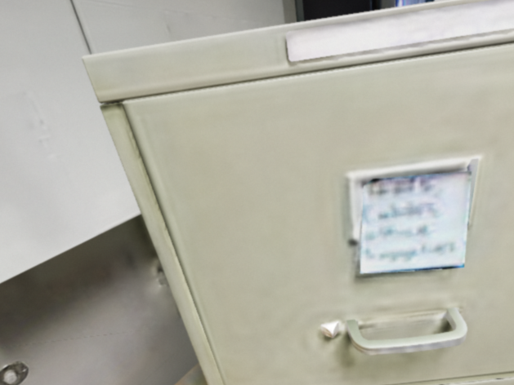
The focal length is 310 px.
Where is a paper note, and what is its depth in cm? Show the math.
Pixel: (414, 209)
Opposite edges: (362, 224), (468, 219)
Size in the image = sqrt((468 - 362)^2 + (224 - 219)^2) = 106 px
Physical size: about 7.4 cm
Depth = focal length * physical size / size in the image = 310 * 7.4 / 106 = 21.6 cm
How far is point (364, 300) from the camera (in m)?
0.259
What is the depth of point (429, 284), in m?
0.253
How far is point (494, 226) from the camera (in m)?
0.229
